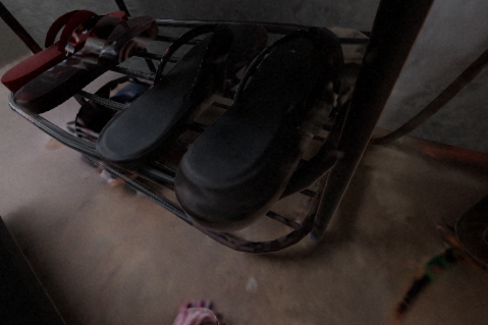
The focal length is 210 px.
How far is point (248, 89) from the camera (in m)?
0.204
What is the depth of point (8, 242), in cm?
29.6
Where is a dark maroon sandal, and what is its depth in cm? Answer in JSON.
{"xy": [105, 50], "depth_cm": 33.3}
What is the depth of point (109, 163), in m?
0.185
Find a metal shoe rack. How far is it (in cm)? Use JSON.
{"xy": [374, 85], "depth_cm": 10.6}
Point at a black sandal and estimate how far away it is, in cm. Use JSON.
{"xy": [206, 61], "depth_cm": 20.6}
